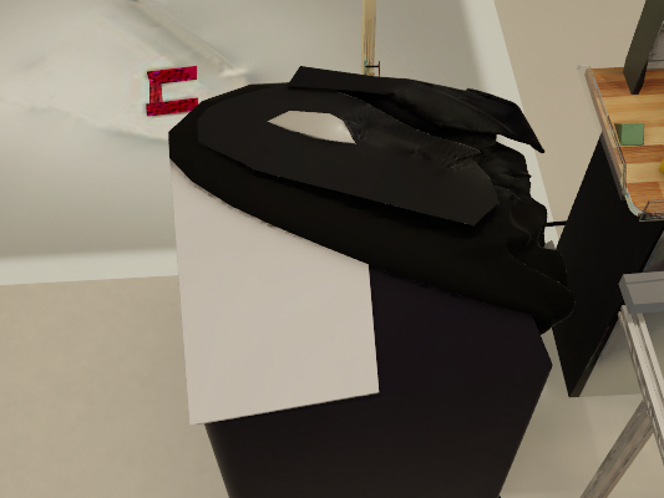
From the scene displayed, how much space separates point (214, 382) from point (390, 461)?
0.284m

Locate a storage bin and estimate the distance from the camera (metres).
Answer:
[344, 400], 0.926 metres

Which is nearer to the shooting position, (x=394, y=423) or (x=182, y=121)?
(x=394, y=423)

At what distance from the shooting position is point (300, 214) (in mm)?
1051

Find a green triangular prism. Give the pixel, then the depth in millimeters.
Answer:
(624,135), 1071 millimeters

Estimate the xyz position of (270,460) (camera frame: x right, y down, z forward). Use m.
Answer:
(-0.075, 0.259, 1.018)

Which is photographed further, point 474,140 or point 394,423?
point 474,140

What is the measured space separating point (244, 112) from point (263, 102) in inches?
1.23

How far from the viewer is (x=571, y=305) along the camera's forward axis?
976mm

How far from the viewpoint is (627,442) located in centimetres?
95.1

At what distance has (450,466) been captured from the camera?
1134mm

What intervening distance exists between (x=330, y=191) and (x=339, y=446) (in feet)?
1.045

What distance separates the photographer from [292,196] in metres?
1.061

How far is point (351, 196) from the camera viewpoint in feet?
3.462

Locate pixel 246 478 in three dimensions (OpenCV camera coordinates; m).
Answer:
(-0.109, 0.291, 1.053)

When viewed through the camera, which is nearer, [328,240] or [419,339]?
[419,339]

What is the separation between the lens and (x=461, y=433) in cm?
104.9

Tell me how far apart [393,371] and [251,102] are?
44.9 centimetres

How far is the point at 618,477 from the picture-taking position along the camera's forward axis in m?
1.031
